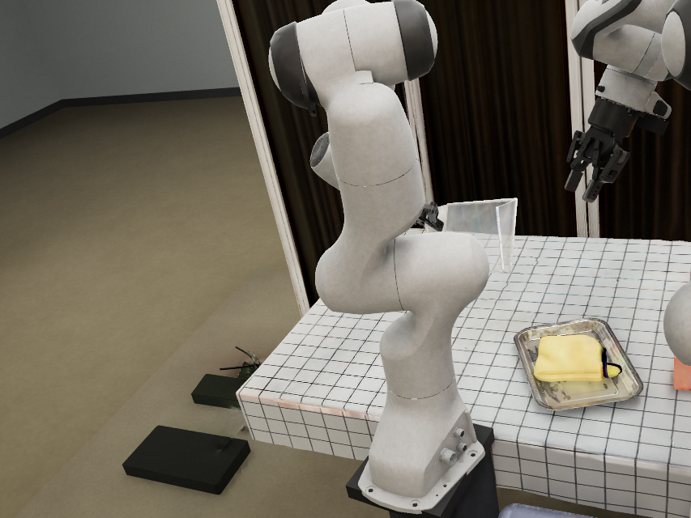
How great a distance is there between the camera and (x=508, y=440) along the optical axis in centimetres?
125.7

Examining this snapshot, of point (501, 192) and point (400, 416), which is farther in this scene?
point (501, 192)

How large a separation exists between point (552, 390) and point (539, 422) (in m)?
0.085

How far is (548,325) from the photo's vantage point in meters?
1.467

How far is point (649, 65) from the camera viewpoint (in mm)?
1122

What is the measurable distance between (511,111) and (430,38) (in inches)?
44.98

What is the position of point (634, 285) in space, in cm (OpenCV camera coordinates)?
(61.6, 5.6, 156.7)

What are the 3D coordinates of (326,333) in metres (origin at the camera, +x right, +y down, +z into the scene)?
(-0.043, 0.165, 1.640)

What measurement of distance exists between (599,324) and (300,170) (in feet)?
3.187

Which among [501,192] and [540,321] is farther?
[501,192]

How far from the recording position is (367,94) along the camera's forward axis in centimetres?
90.1

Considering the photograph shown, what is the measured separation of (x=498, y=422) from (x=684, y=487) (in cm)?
30.7

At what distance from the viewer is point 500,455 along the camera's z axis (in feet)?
4.210

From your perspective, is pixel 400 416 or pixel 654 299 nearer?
pixel 400 416

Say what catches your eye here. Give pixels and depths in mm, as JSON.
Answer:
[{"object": "yellow cloth", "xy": [568, 363], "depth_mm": 1329}]

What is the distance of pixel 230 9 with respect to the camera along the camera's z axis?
184.0 cm

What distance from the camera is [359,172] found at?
93.0 cm

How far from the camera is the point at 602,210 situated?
202.3 centimetres
